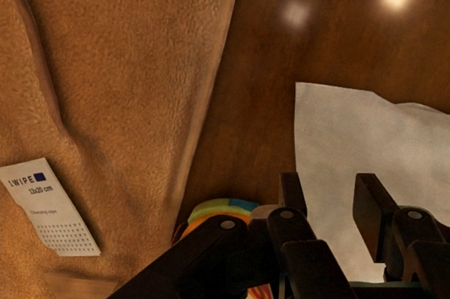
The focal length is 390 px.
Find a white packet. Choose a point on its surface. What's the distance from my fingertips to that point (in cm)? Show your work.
Where the fingertips would meet: pixel (324, 192), depth ~ 17.0 cm
White packet: pixel (56, 211), depth ~ 28.0 cm
Ahead = object depth - fingertip depth = 28.0 - 17.0 = 11.0 cm
Right of the fingertips ~ -17.3 cm
Down from the fingertips ~ 1.7 cm
Total distance = sqrt(ahead**2 + right**2 + down**2) = sqrt(11.0**2 + (-17.3)**2 + 1.7**2) = 20.6 cm
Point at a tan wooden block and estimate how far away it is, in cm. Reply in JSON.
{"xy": [75, 290], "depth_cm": 30.5}
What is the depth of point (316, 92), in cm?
27.4
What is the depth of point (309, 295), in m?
0.082
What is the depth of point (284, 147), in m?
0.290
